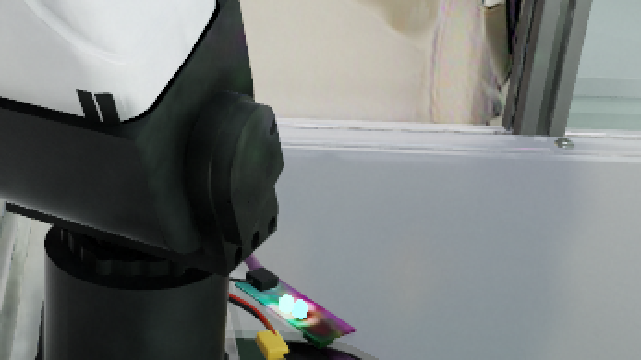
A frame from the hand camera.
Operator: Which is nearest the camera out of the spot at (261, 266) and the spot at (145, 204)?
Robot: Going with the spot at (145, 204).
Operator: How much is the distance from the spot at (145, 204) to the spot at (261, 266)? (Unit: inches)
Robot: I'd say 7.5 inches.
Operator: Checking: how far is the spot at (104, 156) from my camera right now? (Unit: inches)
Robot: Estimated at 10.3 inches.
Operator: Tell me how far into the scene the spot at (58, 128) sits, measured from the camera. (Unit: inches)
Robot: 10.2 inches from the camera.
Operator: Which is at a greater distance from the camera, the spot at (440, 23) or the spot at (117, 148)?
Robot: Farther: the spot at (440, 23)
